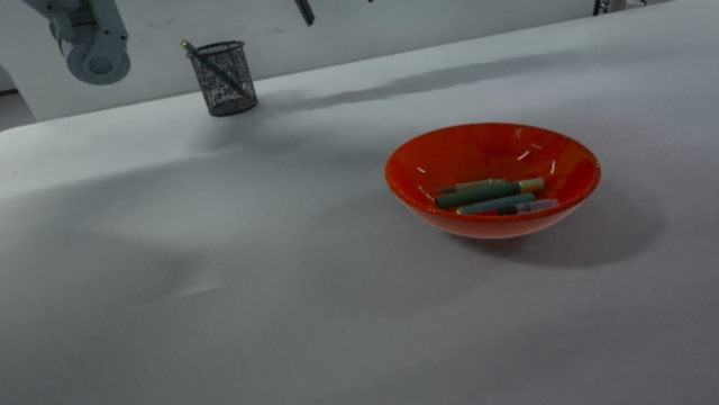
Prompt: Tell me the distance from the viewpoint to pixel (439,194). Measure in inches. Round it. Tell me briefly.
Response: Roughly 14 inches from the viewpoint.

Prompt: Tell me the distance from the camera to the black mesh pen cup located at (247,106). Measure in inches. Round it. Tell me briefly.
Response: I'd estimate 27 inches.

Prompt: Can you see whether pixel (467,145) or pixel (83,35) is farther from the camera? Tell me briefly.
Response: Looks like pixel (83,35).

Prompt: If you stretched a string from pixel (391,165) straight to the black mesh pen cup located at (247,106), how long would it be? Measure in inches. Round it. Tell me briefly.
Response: They're about 17 inches apart.

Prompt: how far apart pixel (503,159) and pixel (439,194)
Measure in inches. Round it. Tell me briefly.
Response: It comes to 3 inches.

